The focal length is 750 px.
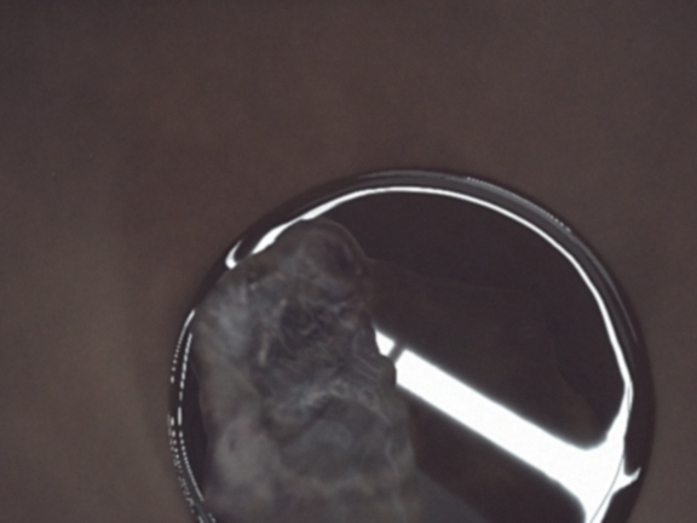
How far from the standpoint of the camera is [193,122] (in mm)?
82

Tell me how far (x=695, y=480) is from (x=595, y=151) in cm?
3.8

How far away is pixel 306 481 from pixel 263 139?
1.61 inches

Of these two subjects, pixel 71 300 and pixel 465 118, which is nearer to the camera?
pixel 71 300

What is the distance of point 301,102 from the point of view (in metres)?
0.091

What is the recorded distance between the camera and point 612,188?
0.290ft

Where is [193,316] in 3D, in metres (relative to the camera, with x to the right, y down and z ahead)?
(-0.020, 0.007, 0.095)

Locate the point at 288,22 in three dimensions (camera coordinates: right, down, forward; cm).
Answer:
(-0.6, -2.5, 8.0)

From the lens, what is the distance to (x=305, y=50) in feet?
0.277

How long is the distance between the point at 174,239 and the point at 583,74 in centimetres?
5.0

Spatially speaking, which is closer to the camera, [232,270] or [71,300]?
[71,300]

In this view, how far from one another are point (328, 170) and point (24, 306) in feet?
0.162

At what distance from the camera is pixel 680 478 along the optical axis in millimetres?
73

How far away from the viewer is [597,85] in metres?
0.081

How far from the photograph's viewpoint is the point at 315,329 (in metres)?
0.095

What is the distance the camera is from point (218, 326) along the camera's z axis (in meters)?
0.093

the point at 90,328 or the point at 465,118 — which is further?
the point at 465,118
